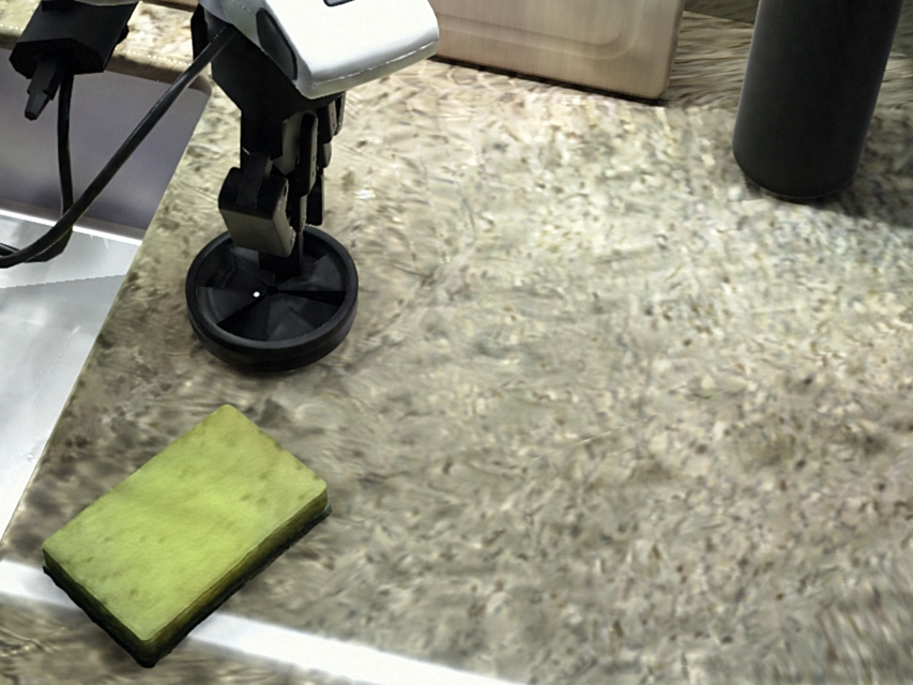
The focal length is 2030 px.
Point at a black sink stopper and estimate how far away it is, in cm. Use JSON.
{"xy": [231, 297], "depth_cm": 101.0}
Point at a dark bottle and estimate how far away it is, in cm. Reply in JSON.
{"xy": [821, 51], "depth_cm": 99.8}
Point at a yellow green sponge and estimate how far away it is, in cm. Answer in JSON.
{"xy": [158, 517], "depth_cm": 92.4}
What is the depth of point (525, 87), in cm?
113.1
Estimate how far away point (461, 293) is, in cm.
103.7
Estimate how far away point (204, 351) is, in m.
1.008
